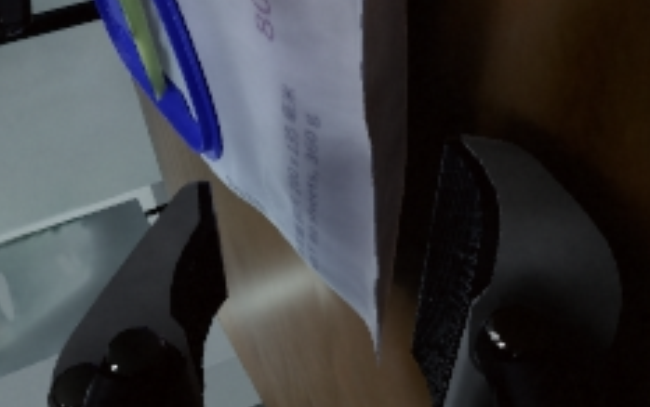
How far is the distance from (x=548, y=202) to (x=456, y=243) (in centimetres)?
1.9

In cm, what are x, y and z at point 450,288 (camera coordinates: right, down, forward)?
(2.2, 1.5, 10.9)

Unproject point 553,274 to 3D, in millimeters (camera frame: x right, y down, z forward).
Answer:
(31, 10, 85)

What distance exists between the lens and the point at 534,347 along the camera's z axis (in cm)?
7.7

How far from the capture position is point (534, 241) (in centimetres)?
8.6

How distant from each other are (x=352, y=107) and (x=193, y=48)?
61mm

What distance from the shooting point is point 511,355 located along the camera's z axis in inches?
3.04

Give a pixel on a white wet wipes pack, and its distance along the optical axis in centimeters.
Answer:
[246,6], 12.9 centimeters

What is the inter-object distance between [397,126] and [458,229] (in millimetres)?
30

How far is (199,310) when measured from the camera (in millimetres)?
114

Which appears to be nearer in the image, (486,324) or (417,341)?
(486,324)

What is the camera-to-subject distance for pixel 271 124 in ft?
0.46

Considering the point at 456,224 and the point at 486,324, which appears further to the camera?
the point at 456,224

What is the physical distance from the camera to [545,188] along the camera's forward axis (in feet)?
0.30

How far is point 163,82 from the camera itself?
203 mm

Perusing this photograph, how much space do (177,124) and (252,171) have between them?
0.170 feet

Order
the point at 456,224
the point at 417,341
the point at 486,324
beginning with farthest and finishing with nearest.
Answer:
the point at 417,341 > the point at 456,224 > the point at 486,324

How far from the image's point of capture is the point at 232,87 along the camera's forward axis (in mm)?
154
